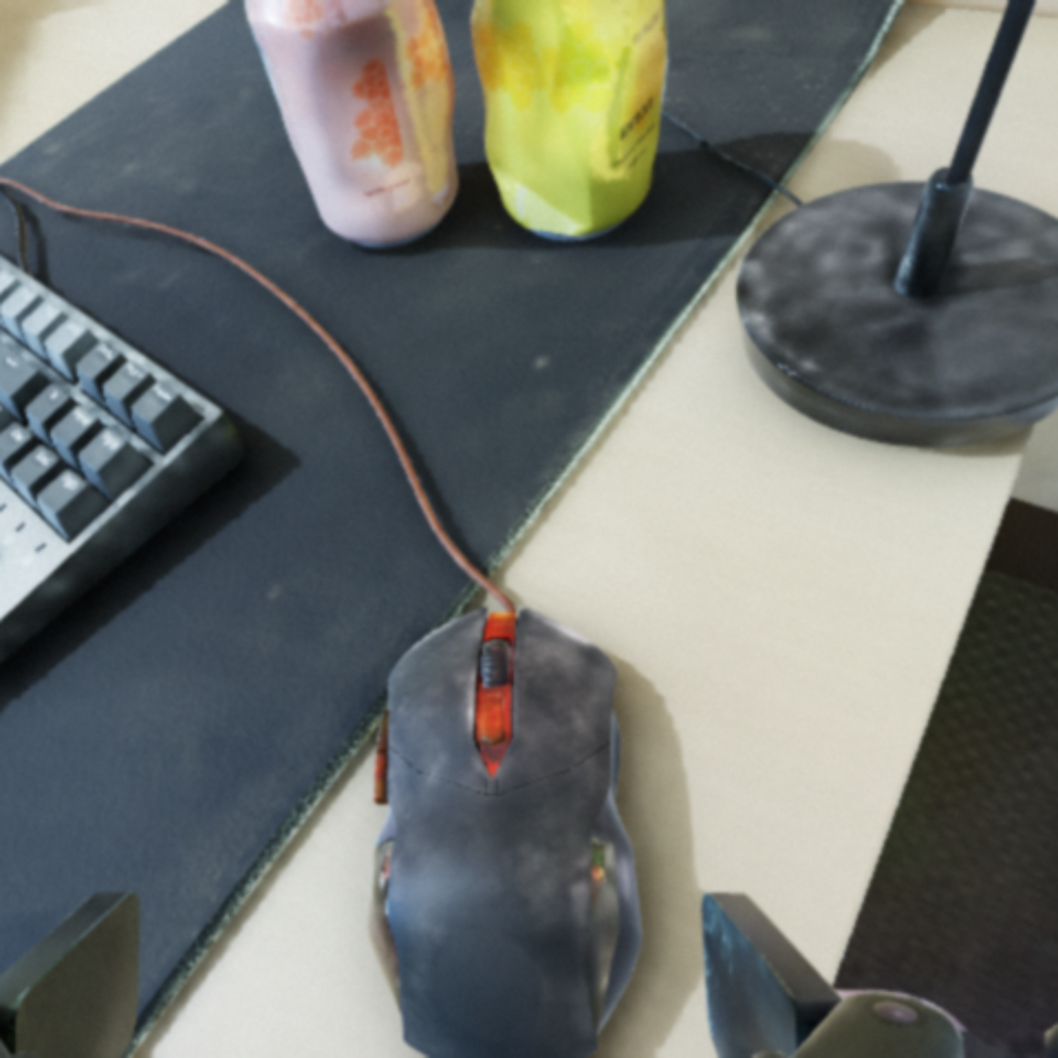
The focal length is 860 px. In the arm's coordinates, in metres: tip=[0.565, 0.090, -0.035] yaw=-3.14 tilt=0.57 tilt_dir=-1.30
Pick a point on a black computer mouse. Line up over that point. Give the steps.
Black computer mouse: at (452, 929)
Where the gripper would land: (476, 975)
Gap right in the picture ≈ -0.004 m
Gap up in the picture ≈ 0.008 m
Picture right, in the arm's axes = (cos(yaw), sin(yaw)) = (cos(-3.14), sin(-3.14)) = (-1.000, -0.002)
Picture up, in the arm's axes = (-sin(yaw), cos(yaw)) = (0.002, -1.000)
Move = gap right · picture right + gap up · picture up = -0.004 · (-1.000, -0.002) + 0.008 · (0.002, -1.000) = (0.004, -0.008) m
Target = tip + move = (0.565, 0.090) + (0.004, -0.008) = (0.569, 0.082) m
Length of the move = √(0.004² + (-0.008)²) = 0.009 m
Already lined up (within 0.02 m)? 0.009 < 0.02, so yes
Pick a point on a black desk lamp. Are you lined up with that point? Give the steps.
Black desk lamp: at (920, 298)
Where the gripper would land: (476, 975)
Gap right in the picture ≈ 0.155 m
Gap up in the picture ≈ 0.207 m
Picture right, in the arm's axes = (cos(yaw), sin(yaw)) = (cos(-3.14), sin(-3.14)) = (-1.000, -0.002)
Picture up, in the arm's axes = (-sin(yaw), cos(yaw)) = (0.002, -1.000)
Move = gap right · picture right + gap up · picture up = 0.155 · (-1.000, -0.002) + 0.207 · (0.002, -1.000) = (-0.155, -0.207) m
Target = tip + move = (0.565, 0.090) + (-0.155, -0.207) = (0.410, -0.117) m
Length of the move = √((-0.155)² + (-0.207)²) = 0.259 m
Lined up (within 0.02 m)? 0.259 ≥ 0.02, so no
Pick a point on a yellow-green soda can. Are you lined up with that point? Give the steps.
Yellow-green soda can: at (536, 87)
Where the gripper would land: (476, 975)
Gap right in the picture ≈ 0.031 m
Gap up in the picture ≈ 0.289 m
Picture right, in the arm's axes = (cos(yaw), sin(yaw)) = (cos(-3.14), sin(-3.14)) = (-1.000, -0.002)
Picture up, in the arm's axes = (-sin(yaw), cos(yaw)) = (0.002, -1.000)
Move = gap right · picture right + gap up · picture up = 0.031 · (-1.000, -0.002) + 0.289 · (0.002, -1.000) = (-0.030, -0.289) m
Target = tip + move = (0.565, 0.090) + (-0.030, -0.289) = (0.535, -0.199) m
Length of the move = √((-0.030)² + (-0.289)²) = 0.291 m
Lined up (within 0.02 m)? 0.291 ≥ 0.02, so no
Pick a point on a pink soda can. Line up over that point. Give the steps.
Pink soda can: at (336, 106)
Where the gripper would land: (476, 975)
Gap right in the picture ≈ -0.045 m
Gap up in the picture ≈ 0.291 m
Picture right, in the arm's axes = (cos(yaw), sin(yaw)) = (cos(-3.14), sin(-3.14)) = (-1.000, -0.002)
Picture up, in the arm's axes = (-sin(yaw), cos(yaw)) = (0.002, -1.000)
Move = gap right · picture right + gap up · picture up = -0.045 · (-1.000, -0.002) + 0.291 · (0.002, -1.000) = (0.046, -0.291) m
Target = tip + move = (0.565, 0.090) + (0.046, -0.291) = (0.611, -0.201) m
Length of the move = √(0.046² + (-0.291)²) = 0.295 m
Already lined up (within 0.02 m)? 0.295 ≥ 0.02, so no
